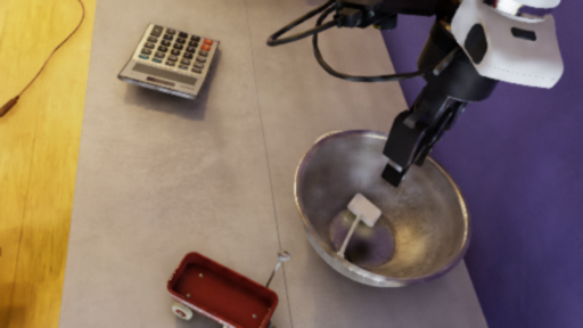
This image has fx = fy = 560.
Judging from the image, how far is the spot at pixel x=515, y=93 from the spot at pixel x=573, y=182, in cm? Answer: 12.9 centimeters
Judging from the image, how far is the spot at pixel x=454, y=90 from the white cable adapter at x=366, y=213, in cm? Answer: 21.3 centimeters
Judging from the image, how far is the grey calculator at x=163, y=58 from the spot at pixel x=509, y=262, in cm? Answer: 49.9 centimeters
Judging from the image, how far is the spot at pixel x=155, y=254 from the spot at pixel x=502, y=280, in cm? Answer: 39.3 centimeters
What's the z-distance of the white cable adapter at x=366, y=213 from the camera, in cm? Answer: 65.6 centimeters
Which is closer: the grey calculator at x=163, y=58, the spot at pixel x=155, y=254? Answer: the spot at pixel x=155, y=254
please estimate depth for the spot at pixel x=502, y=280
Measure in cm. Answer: 64.7 centimeters
